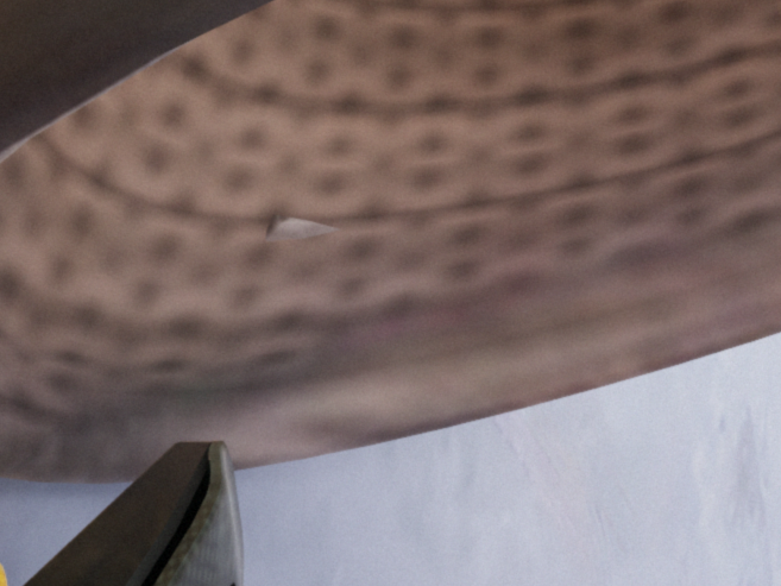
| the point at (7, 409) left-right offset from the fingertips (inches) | left by 5.6 |
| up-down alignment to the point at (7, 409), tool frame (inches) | down by 5.7 |
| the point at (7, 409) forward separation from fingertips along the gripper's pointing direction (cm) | 17.3 |
